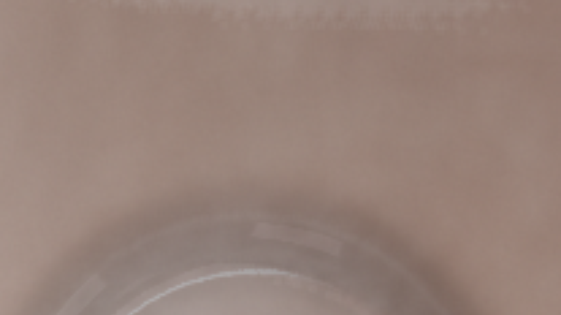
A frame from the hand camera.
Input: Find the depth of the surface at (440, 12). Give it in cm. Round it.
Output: 15 centimeters.
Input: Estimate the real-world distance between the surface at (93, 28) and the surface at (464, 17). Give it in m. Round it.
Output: About 0.03 meters.
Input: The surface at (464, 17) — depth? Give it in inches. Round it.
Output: The surface at (464, 17) sits about 6 inches away.
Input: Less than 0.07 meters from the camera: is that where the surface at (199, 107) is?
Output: No.
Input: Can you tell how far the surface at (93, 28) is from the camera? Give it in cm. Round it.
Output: 15 centimeters.
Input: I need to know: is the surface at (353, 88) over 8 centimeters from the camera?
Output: Yes.
